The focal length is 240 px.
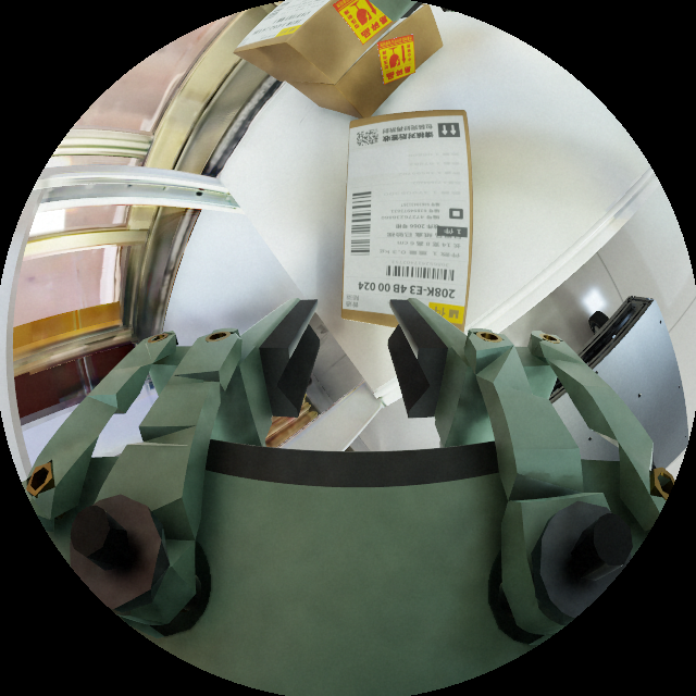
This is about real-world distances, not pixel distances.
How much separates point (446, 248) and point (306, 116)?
0.250 metres

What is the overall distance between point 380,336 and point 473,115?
0.228 m

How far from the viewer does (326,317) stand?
241 millimetres

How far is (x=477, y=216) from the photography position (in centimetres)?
15.2

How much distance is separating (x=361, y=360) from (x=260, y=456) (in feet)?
0.686

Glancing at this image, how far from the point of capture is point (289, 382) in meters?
0.067

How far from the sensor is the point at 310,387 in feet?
4.191

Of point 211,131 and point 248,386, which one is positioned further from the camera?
point 211,131

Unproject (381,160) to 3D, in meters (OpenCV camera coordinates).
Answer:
(0.020, -0.115, 0.118)

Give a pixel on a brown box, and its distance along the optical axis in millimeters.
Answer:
[432,264], 124 millimeters

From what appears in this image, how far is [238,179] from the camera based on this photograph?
0.849ft

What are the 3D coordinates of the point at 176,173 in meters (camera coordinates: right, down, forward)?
(-0.231, -0.235, 0.210)

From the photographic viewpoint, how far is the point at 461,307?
0.399 ft

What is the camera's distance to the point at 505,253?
0.150 m

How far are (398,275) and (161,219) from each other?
0.494 metres

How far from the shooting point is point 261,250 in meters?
0.532

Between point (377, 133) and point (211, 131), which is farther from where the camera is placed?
point (211, 131)

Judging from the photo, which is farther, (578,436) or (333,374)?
(333,374)

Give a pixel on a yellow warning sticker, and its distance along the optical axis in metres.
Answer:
[386,74], 0.116 metres
